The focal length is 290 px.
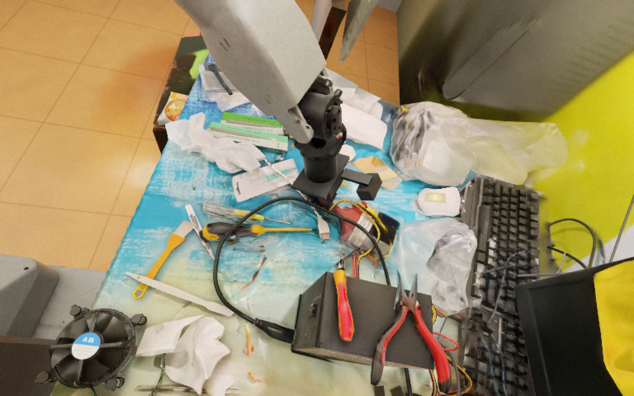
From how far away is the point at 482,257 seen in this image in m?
0.582

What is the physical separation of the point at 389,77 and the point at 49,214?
202.9 cm

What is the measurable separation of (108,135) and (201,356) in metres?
1.350

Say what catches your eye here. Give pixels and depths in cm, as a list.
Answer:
- red handled pliers [408,308]: 36.0 cm
- crumpled white sheet [190,359]: 41.2 cm
- large plastic bag [437,156]: 65.7 cm
- wide paintbrush [389,237]: 57.9 cm

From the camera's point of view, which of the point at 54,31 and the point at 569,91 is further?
the point at 54,31

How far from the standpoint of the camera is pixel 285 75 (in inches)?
12.95

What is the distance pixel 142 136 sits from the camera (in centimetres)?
138.7

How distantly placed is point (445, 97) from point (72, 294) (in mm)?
1609

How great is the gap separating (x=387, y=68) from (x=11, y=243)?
222.4cm

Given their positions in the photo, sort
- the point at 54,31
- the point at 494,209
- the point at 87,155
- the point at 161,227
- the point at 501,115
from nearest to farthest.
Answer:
the point at 161,227, the point at 494,209, the point at 501,115, the point at 87,155, the point at 54,31

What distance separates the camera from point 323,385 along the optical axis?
0.446 m

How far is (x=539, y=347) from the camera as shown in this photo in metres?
0.456

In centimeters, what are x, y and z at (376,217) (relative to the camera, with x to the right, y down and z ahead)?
(12.2, 3.9, 59.3)

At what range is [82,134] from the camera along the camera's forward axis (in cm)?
132.0

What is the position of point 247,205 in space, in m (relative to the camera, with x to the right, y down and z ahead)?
(-0.132, 0.013, 0.553)

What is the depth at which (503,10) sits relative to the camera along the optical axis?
1.108 meters

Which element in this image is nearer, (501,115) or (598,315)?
(598,315)

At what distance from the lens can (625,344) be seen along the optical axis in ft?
1.119
